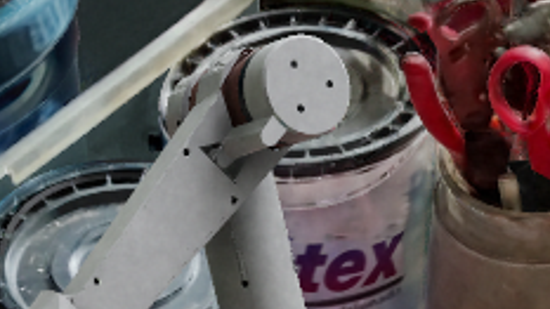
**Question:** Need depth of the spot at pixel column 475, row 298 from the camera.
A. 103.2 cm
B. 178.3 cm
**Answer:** A. 103.2 cm

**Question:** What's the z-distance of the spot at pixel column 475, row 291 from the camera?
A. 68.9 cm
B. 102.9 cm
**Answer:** B. 102.9 cm

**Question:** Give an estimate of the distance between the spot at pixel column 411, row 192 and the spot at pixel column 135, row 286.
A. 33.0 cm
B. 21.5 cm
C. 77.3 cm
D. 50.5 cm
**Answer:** A. 33.0 cm

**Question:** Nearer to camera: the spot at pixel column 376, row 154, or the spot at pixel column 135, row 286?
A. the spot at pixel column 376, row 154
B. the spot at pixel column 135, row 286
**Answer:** B. the spot at pixel column 135, row 286

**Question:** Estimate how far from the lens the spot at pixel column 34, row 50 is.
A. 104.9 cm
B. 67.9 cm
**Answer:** A. 104.9 cm

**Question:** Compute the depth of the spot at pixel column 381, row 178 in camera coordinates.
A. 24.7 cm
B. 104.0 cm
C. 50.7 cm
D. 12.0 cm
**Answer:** B. 104.0 cm

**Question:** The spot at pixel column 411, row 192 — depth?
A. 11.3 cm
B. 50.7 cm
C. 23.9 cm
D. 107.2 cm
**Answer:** D. 107.2 cm

